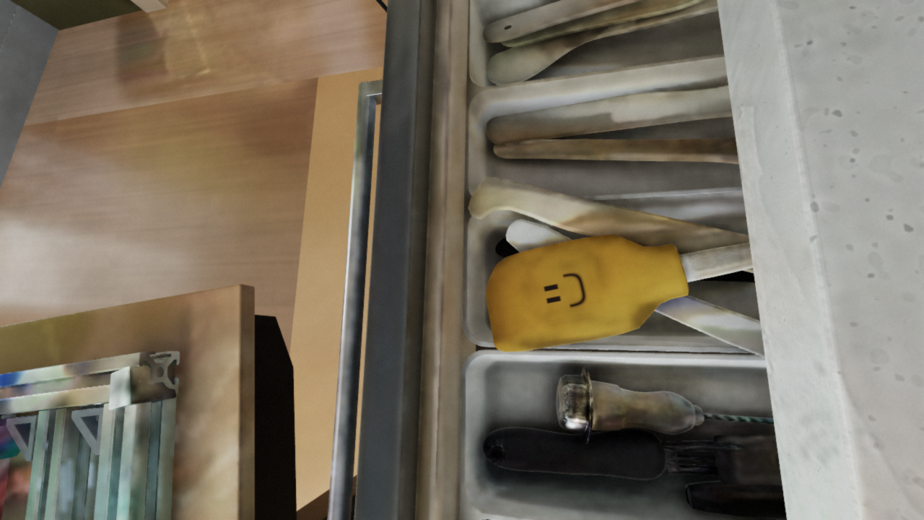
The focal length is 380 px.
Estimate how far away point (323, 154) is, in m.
1.277
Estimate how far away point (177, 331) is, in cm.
37.4
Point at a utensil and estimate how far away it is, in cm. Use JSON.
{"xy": [583, 398], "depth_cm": 23.3}
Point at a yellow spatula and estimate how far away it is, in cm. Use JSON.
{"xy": [589, 292], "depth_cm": 22.8}
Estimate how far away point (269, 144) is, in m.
1.342
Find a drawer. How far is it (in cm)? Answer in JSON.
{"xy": [402, 297], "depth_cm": 19.5}
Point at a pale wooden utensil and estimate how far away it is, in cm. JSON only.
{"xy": [486, 196], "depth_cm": 26.0}
